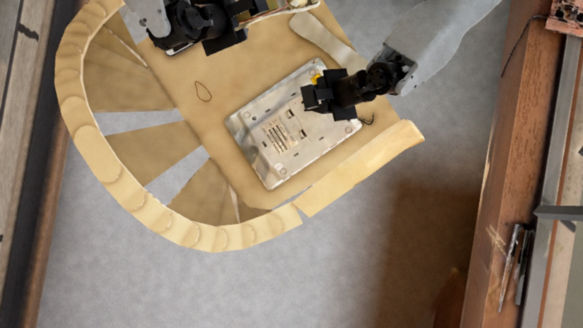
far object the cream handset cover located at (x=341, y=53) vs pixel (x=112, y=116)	Pixel (x=112, y=116)
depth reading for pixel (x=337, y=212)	8 ft
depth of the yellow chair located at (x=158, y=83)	6 ft
